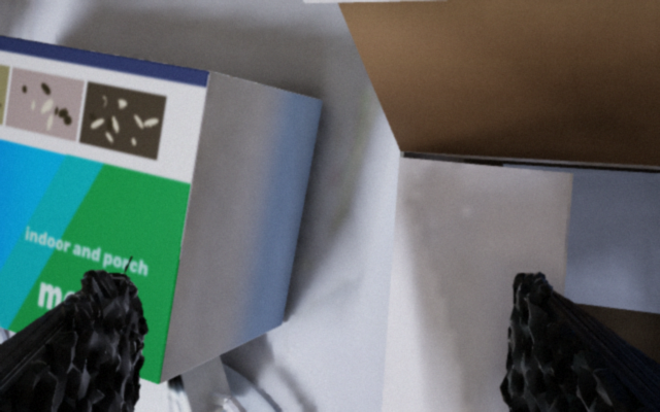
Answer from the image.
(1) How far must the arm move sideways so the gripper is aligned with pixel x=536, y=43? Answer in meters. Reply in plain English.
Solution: The side-to-side move that centers the gripper on pixel x=536, y=43 is 0.032 meters to the right.
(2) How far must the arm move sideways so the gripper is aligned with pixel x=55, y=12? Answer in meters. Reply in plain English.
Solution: The side-to-side move that centers the gripper on pixel x=55, y=12 is 0.106 meters to the left.
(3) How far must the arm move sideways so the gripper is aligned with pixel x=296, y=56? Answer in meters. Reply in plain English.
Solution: The side-to-side move that centers the gripper on pixel x=296, y=56 is 0.010 meters to the left.
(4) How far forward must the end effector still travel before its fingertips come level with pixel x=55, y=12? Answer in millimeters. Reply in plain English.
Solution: Looking down the gripper's axis, the fingertips are behind pixel x=55, y=12 by 189 millimeters.
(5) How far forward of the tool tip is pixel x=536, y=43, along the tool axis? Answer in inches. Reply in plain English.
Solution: To be level with pixel x=536, y=43, the gripper must still advance 1.0 inches.
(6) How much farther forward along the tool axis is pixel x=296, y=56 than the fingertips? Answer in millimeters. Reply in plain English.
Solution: To be level with pixel x=296, y=56, the gripper must still advance 146 millimeters.
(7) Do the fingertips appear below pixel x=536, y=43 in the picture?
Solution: Yes.
